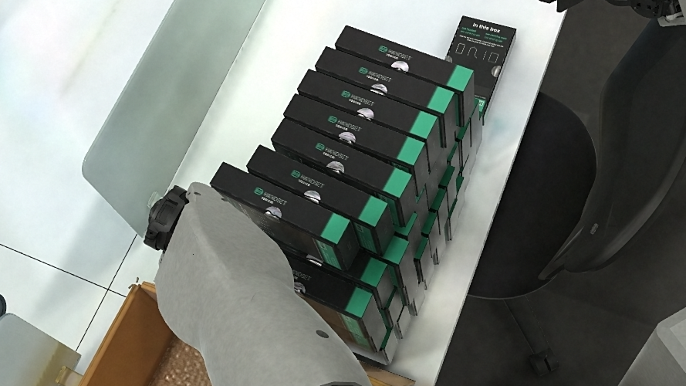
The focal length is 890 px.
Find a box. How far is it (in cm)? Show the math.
Location: (325, 190)
Edge pixels: (248, 161), (393, 234)
Span in the image = sqrt((393 - 248)^2 + (234 - 161)^2) = 162 px
Real span ≈ 22.1 cm
Distance from the camera = focal length * real span / span in the image = 890 * 22.1 / 162 = 121.4 cm
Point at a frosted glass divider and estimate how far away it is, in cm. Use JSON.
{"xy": [154, 132], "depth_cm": 158.1}
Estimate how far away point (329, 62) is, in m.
1.269
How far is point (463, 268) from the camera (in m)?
1.526
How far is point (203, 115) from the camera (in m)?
1.740
